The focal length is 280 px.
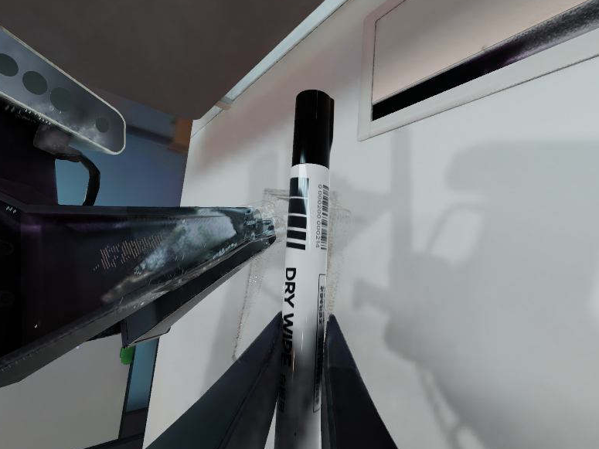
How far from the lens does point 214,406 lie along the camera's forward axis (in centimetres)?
6.7

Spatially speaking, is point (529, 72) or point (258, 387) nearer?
point (258, 387)

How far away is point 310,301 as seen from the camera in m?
0.096

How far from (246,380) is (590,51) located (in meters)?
0.193

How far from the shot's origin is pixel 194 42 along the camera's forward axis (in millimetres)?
349

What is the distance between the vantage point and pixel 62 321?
97 mm

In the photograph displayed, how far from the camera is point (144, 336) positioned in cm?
13.5

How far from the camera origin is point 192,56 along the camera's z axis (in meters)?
0.374

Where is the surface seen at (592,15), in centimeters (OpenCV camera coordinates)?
(13.9, -9.9, 11.5)

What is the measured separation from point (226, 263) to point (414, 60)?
190 millimetres

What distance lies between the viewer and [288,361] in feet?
0.309

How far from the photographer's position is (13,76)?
12.3 centimetres

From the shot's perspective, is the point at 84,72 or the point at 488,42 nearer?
the point at 488,42

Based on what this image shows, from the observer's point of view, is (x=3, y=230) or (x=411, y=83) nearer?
(x=3, y=230)

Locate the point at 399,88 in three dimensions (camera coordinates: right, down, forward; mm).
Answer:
(77, -101, 201)

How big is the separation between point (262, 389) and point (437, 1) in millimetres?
250

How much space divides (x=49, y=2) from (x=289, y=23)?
244 millimetres
